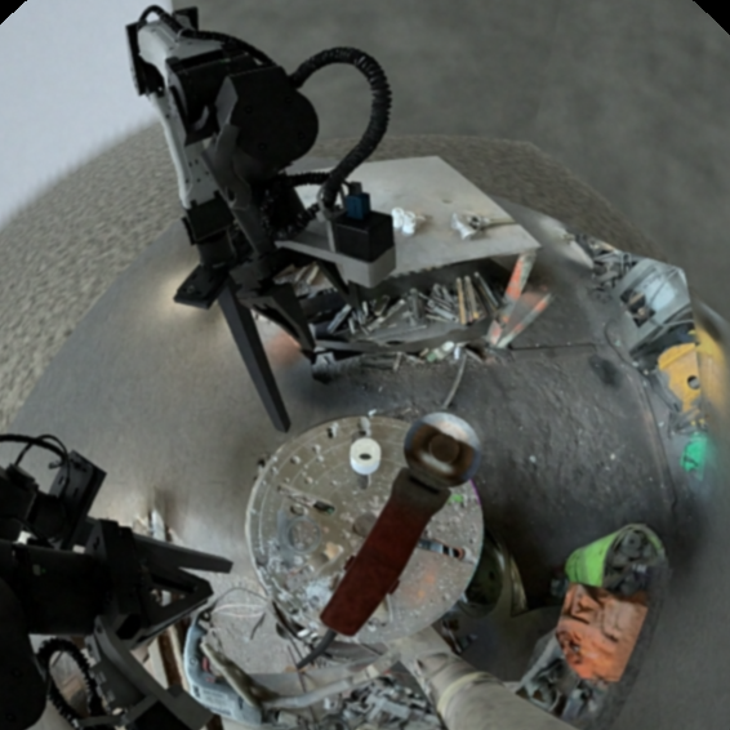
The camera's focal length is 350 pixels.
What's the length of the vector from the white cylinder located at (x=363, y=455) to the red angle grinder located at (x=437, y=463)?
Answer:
10.7 cm
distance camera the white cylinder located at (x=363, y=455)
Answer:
41.3 cm
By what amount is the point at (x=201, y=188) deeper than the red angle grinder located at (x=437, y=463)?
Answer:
10.5 cm
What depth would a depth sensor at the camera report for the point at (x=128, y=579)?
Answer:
13.6 cm
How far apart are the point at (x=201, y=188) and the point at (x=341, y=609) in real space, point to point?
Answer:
57.2 cm
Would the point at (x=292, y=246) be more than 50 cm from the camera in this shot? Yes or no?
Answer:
no
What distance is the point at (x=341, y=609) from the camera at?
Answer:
27.5 cm
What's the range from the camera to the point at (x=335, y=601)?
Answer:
28.0 cm
